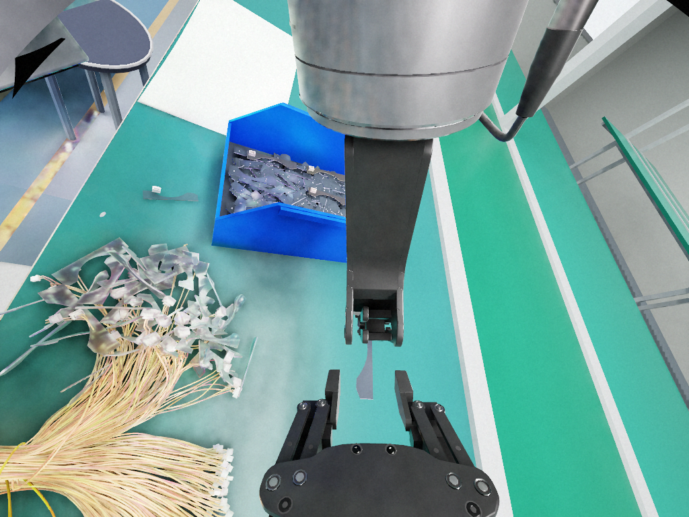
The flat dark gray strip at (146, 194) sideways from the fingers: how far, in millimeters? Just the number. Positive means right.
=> -214
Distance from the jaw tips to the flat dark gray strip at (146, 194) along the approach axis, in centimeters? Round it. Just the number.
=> 11
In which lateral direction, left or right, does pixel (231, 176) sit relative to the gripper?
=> left
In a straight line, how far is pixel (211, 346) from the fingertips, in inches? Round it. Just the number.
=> 5
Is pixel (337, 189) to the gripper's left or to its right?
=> left
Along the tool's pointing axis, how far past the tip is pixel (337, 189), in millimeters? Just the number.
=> 201
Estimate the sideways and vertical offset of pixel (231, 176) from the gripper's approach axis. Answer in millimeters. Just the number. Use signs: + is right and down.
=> -138, -137
